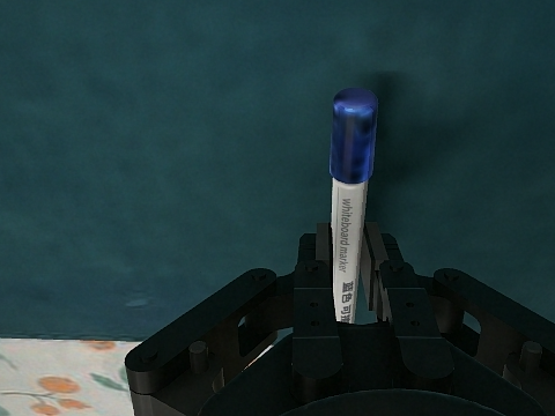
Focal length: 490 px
- pixel (142, 75) depth from viewpoint (centimeters): 19.9
- pixel (49, 27) depth from viewpoint (centimeters): 18.8
- pixel (214, 180) depth from viewpoint (centimeters): 23.4
- pixel (507, 127) depth from viewpoint (centimeters): 19.9
- pixel (451, 335) depth from viewpoint (centimeters): 16.4
- pixel (127, 295) depth from viewpoint (centimeters): 30.2
